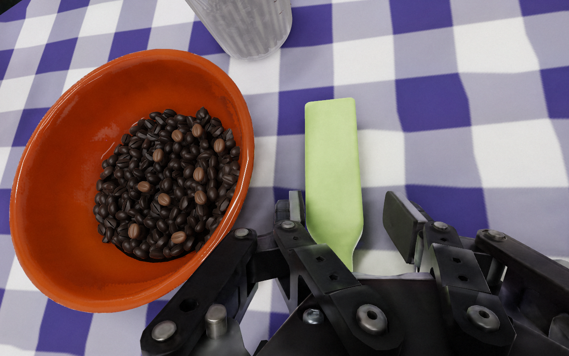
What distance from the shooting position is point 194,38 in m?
0.276

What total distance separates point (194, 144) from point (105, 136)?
7.4 cm

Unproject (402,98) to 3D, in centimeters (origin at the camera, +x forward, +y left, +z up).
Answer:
(21.3, -8.3, 5.6)

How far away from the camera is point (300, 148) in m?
0.219

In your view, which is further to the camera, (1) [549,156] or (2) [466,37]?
(2) [466,37]

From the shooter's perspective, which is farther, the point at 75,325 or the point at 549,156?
the point at 75,325

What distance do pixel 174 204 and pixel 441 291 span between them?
173mm

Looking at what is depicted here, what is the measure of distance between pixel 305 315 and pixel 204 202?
0.420ft

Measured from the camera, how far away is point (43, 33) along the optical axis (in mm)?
330

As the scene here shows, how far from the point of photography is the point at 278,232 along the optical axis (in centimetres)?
11.9

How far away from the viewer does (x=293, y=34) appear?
252 millimetres

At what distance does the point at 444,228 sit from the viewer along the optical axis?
0.399 ft

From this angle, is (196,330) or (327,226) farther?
(327,226)

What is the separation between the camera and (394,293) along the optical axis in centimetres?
9.0

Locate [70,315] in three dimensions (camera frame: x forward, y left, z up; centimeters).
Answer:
(22.0, 15.6, -10.0)

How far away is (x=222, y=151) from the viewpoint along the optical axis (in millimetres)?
204

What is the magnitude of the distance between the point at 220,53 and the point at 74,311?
0.761 ft
